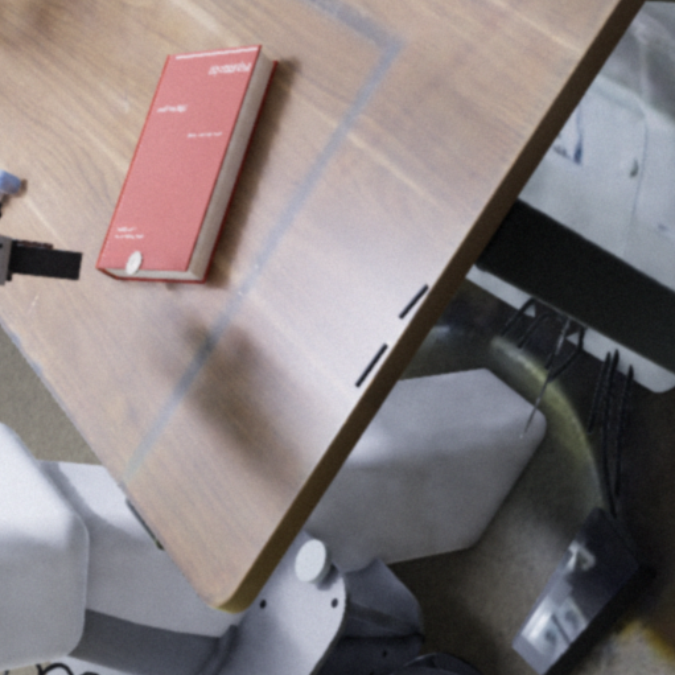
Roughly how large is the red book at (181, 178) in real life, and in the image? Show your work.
True size ≈ 24.2 cm
Endpoints: (148, 281), (225, 48)
Apparent size = √((225 − 148)² + (281 − 48)²) = 245 px
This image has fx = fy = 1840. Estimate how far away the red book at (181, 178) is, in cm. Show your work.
Depth = focal length × true size ÷ apparent size = 1840 × 24.2 ÷ 245 = 181.7 cm
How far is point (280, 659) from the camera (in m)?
2.385
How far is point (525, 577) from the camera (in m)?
2.530
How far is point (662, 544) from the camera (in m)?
2.381
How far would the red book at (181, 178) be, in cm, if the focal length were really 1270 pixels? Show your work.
Depth = focal length × true size ÷ apparent size = 1270 × 24.2 ÷ 245 = 125.4 cm
